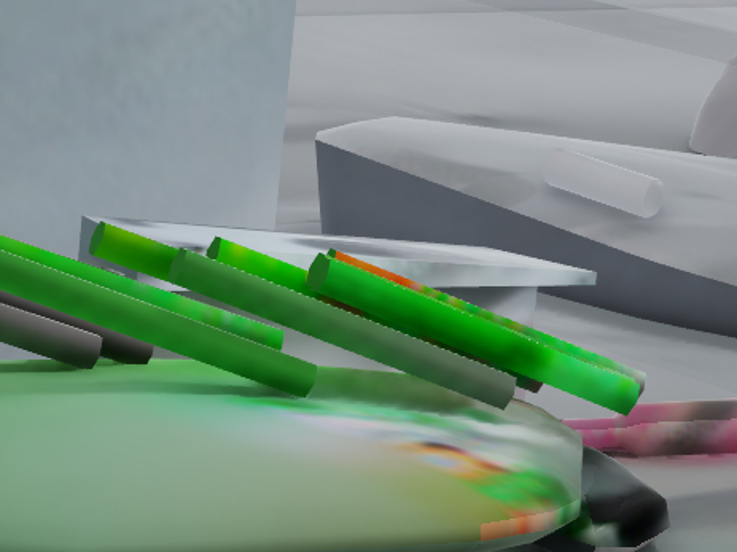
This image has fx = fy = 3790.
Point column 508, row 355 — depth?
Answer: 103.2 centimetres
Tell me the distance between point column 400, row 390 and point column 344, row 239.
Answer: 10.9 centimetres
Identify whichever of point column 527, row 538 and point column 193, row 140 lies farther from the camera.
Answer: point column 193, row 140
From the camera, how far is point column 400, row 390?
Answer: 104.4 centimetres
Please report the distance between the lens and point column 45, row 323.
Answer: 101.0 centimetres
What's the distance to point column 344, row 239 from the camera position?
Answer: 114.3 centimetres
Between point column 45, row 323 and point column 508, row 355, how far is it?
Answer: 12.7 centimetres
